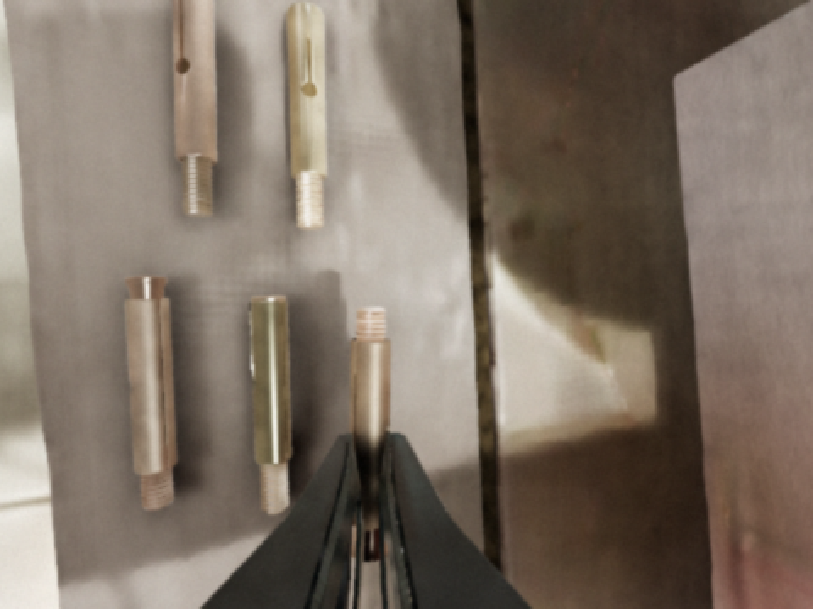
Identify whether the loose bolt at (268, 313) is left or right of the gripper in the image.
left
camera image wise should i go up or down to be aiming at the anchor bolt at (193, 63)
up
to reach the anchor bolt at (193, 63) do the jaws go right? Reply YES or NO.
NO
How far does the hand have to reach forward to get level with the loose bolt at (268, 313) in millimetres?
roughly 26 mm
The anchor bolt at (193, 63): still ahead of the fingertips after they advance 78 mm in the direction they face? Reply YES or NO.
NO
